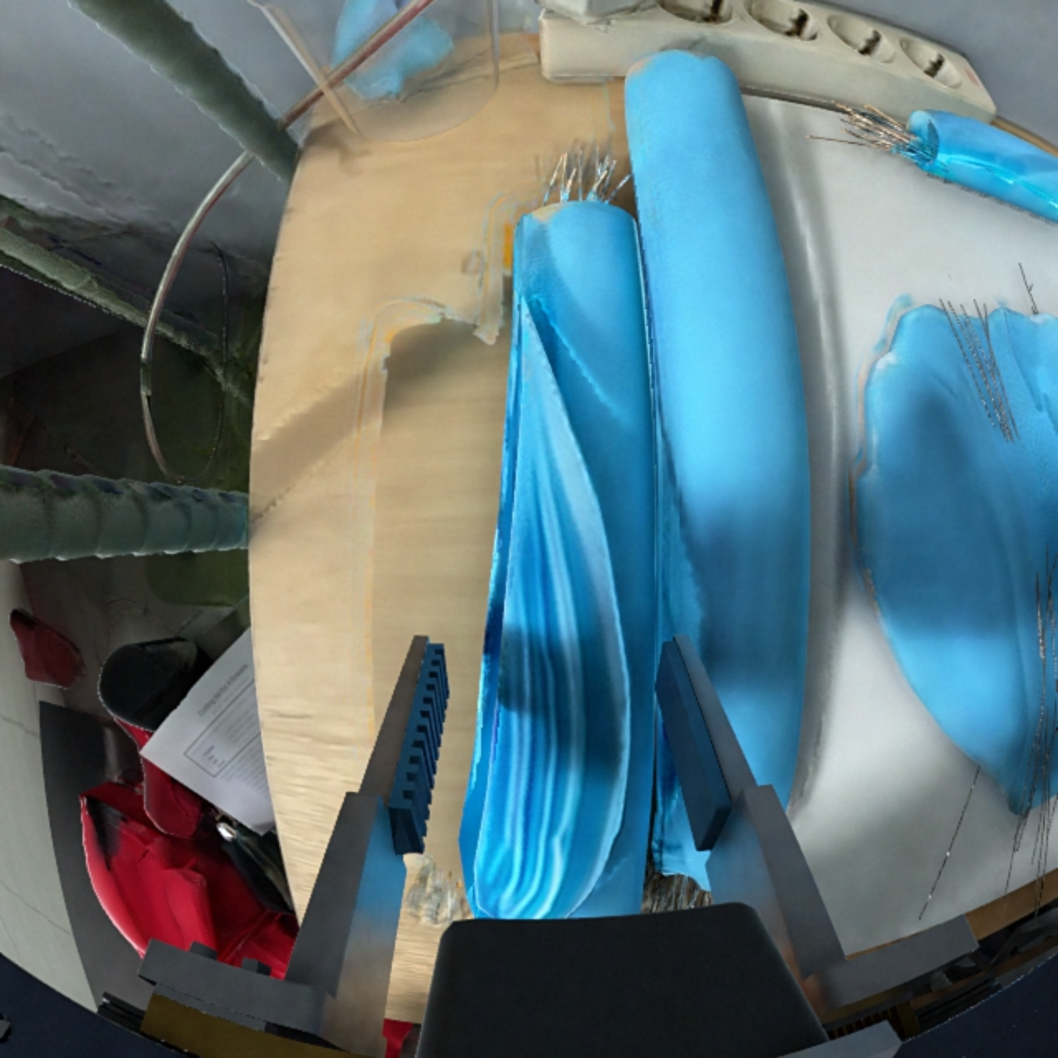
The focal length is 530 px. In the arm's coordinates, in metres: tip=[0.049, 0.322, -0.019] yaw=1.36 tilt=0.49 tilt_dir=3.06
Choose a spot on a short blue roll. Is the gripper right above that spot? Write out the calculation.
Short blue roll: at (996, 162)
Spot straight below the gripper: (552, 663)
Error right in the image ≈ 0.207 m
Error up in the image ≈ 0.202 m
Image right, in the arm's axes = (cos(yaw), sin(yaw)) = (cos(1.36), sin(1.36)) = (0.209, 0.978)
Image up, in the arm's axes = (-sin(yaw), cos(yaw)) = (-0.978, 0.209)
Move = error right * image right + error up * image up = 0.207 * (0.209, 0.978) + 0.202 * (-0.978, 0.209) = (-0.154, 0.245) m
New position = tip + move = (0.049, 0.322) + (-0.154, 0.245) = (-0.105, 0.567) m
Length of the move = sqrt((-0.154)^2 + 0.245^2) = 0.289 m
Lined up (within 0.02 m)? 0.289 >= 0.02, so no
